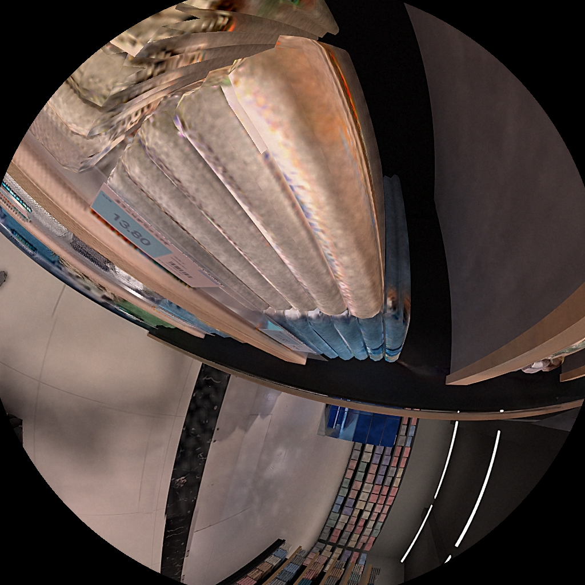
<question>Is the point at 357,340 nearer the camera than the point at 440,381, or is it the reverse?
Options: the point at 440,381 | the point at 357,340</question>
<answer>the point at 357,340</answer>
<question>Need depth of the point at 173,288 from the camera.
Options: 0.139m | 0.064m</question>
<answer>0.139m</answer>
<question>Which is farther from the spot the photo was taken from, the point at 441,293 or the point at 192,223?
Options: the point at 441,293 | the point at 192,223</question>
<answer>the point at 441,293</answer>
